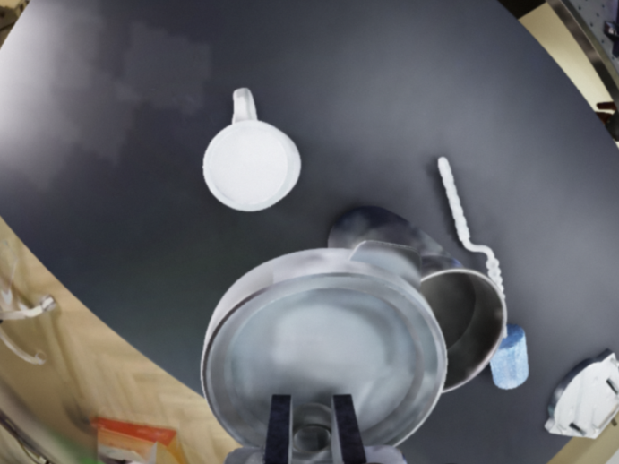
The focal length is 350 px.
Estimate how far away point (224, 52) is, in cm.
37.8
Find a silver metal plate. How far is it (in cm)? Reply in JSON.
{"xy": [580, 391], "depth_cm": 41.5}
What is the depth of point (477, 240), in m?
0.403
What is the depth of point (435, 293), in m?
0.284
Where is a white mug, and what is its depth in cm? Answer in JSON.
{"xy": [248, 182], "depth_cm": 27.0}
